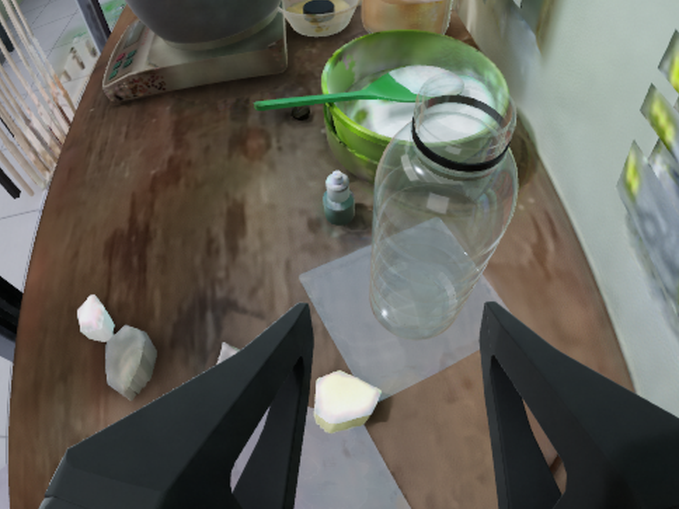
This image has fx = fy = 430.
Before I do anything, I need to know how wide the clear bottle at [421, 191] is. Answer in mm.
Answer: 60 mm
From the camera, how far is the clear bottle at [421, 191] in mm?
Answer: 161 mm
